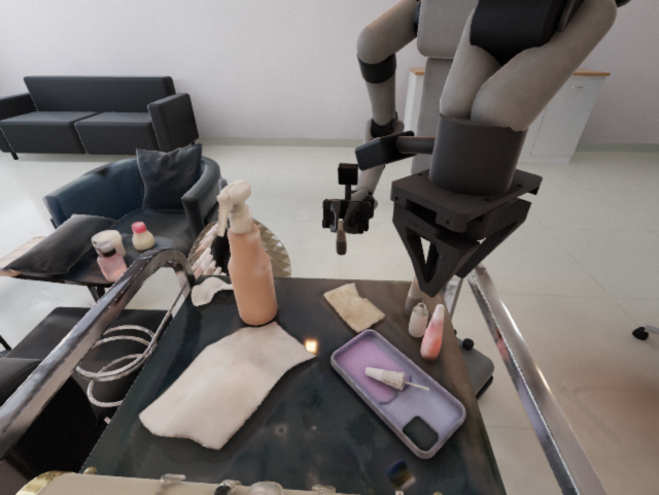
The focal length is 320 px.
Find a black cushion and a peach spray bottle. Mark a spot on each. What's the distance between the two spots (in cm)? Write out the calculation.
Black cushion: pixel (172, 182), depth ≈ 158.2 cm
Peach spray bottle: pixel (244, 246), depth ≈ 39.7 cm
Difference across the image ≈ 73.5 cm
Depth difference = 158.2 − 39.7 = 118.5 cm
Straight-line distance = √(difference across the image² + depth difference²) = √(73.5² + 118.5²) = 139.4 cm
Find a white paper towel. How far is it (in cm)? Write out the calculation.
Pixel: (247, 382)
Edges: (172, 437), (283, 330)
Span in the image = √((283 − 172)² + (437 − 330)²) = 154 px
True span ≈ 17.5 cm
Distance from the camera = focal length × true span / span in the image = 320 × 17.5 / 154 = 36.4 cm
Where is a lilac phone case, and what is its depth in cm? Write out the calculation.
Pixel: (399, 414)
Edges: (350, 340), (447, 438)
Span in the image = √((447 − 350)² + (438 − 340)²) = 138 px
True span ≈ 15.6 cm
Distance from the camera = focal length × true span / span in the image = 320 × 15.6 / 138 = 36.2 cm
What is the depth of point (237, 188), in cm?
36.5
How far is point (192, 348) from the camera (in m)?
0.437
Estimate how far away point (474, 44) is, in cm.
21.0
